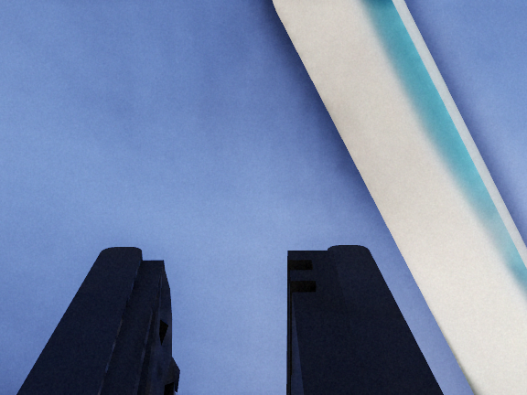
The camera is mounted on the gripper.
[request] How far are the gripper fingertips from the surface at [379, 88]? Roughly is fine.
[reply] ~3 cm.
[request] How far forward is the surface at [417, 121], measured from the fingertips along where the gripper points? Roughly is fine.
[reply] ~1 cm.
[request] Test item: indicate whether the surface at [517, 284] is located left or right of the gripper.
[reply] Right.
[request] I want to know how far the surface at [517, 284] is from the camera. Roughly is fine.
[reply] ~8 cm.
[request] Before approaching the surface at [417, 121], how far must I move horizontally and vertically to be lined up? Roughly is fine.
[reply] Right by 2 cm / up by 2 cm.
